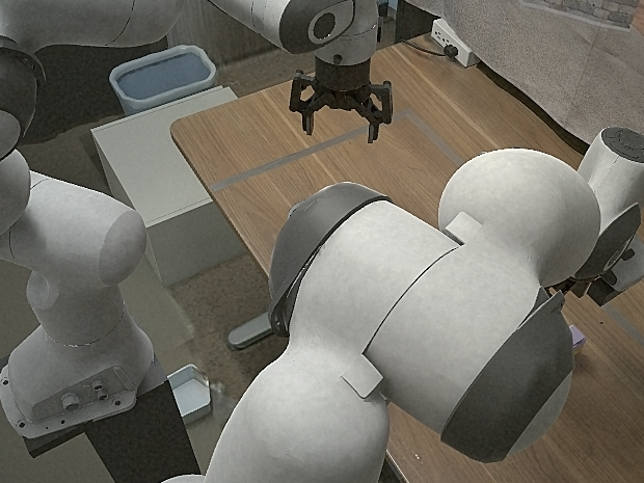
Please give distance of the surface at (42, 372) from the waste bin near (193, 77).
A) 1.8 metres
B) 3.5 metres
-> A
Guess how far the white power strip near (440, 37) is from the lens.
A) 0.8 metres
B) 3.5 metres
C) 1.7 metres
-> C
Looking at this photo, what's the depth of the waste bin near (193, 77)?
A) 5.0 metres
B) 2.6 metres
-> B
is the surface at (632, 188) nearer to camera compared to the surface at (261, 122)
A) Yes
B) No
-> A
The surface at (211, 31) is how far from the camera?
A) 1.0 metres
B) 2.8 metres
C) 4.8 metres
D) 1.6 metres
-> B
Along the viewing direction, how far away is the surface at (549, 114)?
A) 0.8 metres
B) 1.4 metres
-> B
